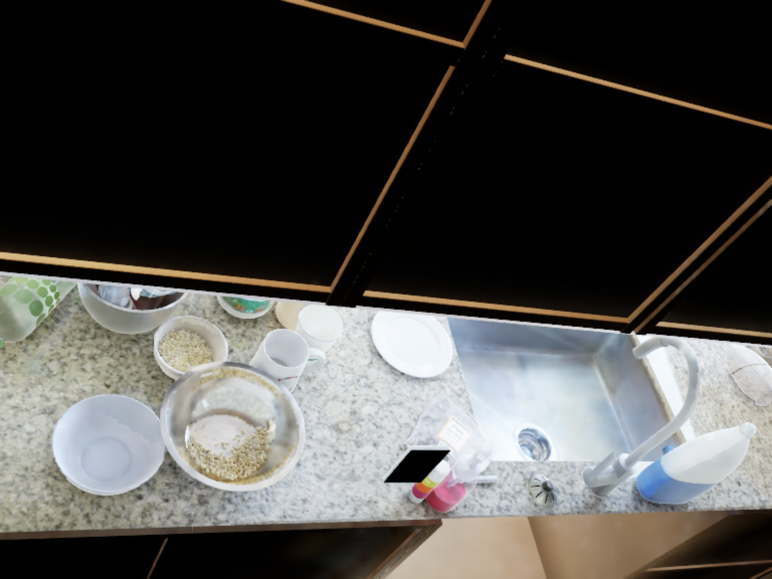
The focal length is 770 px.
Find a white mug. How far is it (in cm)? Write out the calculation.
Location: (279, 352)
Edges: (275, 378), (302, 338)
Size in the image = √((302 - 275)² + (378 - 338)²) = 48 px
Real size ≈ 9.2 cm
Depth = focal length × real size / size in the image = 770 × 9.2 / 48 = 147.6 cm
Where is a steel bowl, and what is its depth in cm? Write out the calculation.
Location: (226, 399)
Edges: (181, 375), (283, 477)
Size in the image = √((283 - 181)² + (477 - 375)²) = 144 px
Real size ≈ 24.3 cm
Depth = focal length × real size / size in the image = 770 × 24.3 / 144 = 129.9 cm
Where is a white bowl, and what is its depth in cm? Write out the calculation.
Location: (126, 454)
Edges: (95, 396), (120, 493)
Size in the image = √((120 - 95)² + (493 - 396)²) = 100 px
Real size ≈ 15.9 cm
Depth = focal length × real size / size in the image = 770 × 15.9 / 100 = 122.4 cm
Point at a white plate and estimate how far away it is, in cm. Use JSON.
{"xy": [433, 347], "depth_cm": 167.8}
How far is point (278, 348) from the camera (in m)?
1.460
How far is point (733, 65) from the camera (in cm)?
68.8
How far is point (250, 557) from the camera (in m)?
1.420
